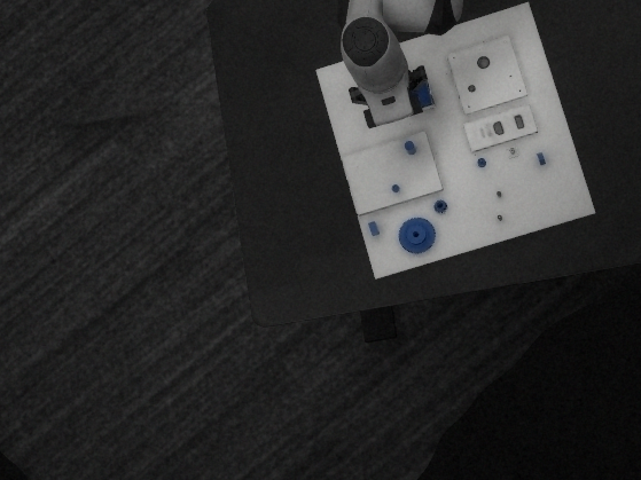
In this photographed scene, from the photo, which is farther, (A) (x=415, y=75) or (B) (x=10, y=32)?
(B) (x=10, y=32)

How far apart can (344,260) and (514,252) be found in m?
0.288

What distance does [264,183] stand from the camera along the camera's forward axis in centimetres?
246.7

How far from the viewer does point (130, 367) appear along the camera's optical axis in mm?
3234

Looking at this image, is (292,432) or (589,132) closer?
(589,132)

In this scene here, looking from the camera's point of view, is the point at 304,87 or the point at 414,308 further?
the point at 414,308

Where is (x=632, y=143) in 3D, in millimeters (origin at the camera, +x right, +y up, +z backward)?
(521, 161, -2366)

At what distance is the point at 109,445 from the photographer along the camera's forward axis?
126.61 inches

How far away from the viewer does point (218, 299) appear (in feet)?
10.570

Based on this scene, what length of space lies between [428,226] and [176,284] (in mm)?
1004

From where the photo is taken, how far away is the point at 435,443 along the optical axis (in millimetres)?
3088

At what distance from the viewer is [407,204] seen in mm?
2411

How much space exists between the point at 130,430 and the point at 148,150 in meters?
0.645

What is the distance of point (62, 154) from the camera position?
3.340 metres

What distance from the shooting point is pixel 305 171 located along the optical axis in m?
2.458

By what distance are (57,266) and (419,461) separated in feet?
3.113

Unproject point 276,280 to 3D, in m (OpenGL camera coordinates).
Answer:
(-0.075, -0.069, -2.438)
